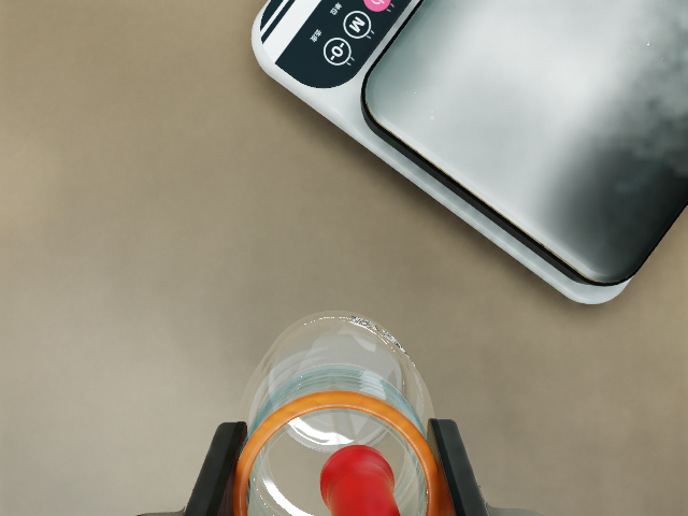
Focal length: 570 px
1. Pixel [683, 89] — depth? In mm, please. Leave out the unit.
237
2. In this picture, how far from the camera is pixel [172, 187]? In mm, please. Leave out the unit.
268
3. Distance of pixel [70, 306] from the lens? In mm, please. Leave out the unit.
267
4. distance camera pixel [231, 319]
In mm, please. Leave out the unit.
268
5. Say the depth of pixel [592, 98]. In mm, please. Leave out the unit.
237
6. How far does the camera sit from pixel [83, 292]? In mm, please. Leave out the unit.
268
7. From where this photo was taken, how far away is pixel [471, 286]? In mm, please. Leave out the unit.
269
